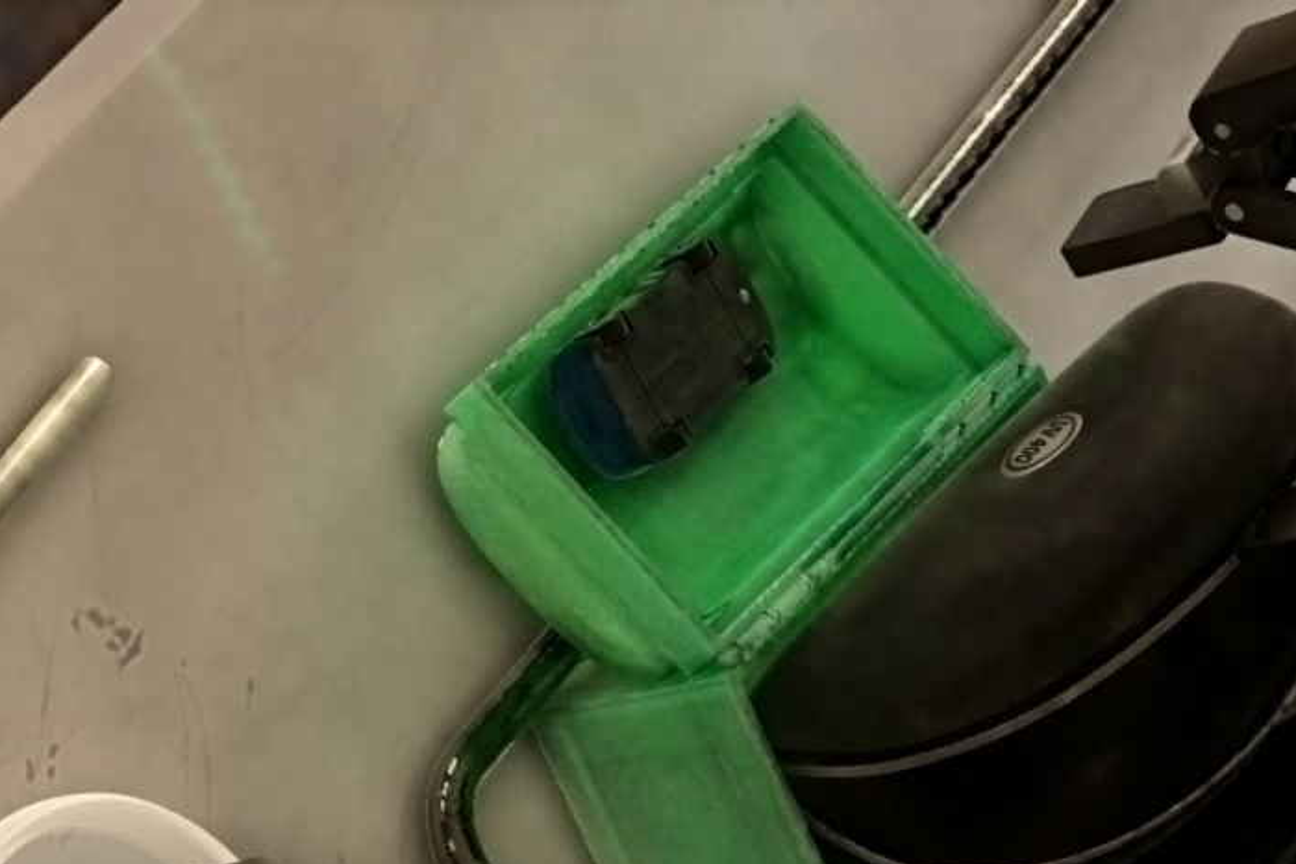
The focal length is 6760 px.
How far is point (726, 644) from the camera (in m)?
1.39
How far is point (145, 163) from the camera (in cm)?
136.2
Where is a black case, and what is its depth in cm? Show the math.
Position in the image: (1004, 681)
Opposite edges: (948, 478), (1240, 770)
Size in the image = √((1240 − 948)² + (770 − 478)²) = 413 px
Actual size ≈ 8.9 cm
Depth = focal length × actual size ÷ size in the image = 6760 × 8.9 ÷ 413 = 145.7 cm
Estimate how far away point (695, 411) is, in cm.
144.1
